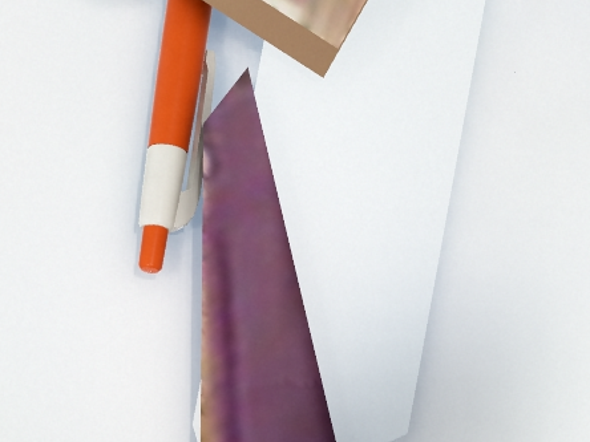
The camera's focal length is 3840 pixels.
- depth to the orange pen seen at (164,198) (inches): 33.9
- the spot at (396,93) z-depth (inches): 34.7
- the purple tapered bar seen at (254,441) camera range (inches): 33.2
- the spot at (214,389) distance from lens (inches): 33.3
- the spot at (363,397) z-depth (inches): 33.7
- lens-to-spot at (343,304) distance (inches): 34.0
- the spot at (217,207) depth from viewpoint (inches): 33.9
- sensor-to-spot at (407,279) distance (inches): 34.1
